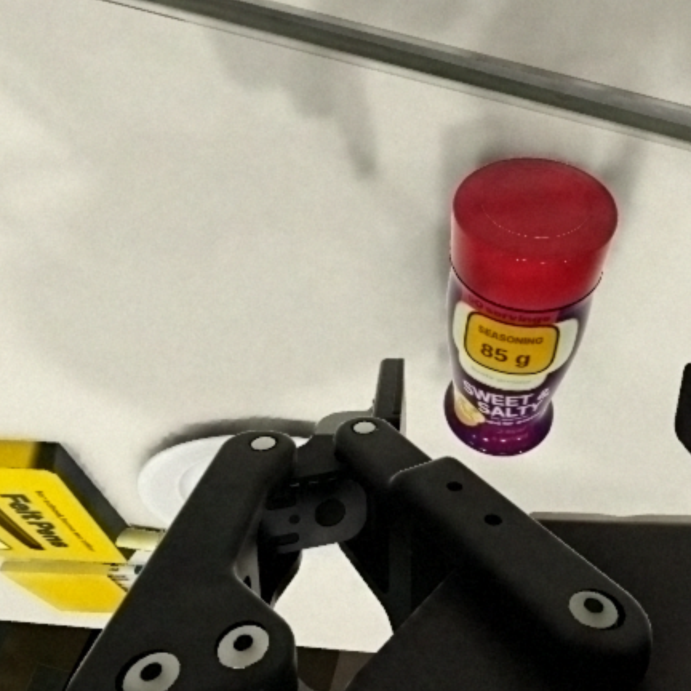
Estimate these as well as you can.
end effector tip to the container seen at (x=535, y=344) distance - 20 mm
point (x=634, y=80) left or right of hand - right
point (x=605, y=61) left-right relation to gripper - right
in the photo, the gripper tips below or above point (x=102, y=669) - above
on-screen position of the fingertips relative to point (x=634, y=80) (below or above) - below
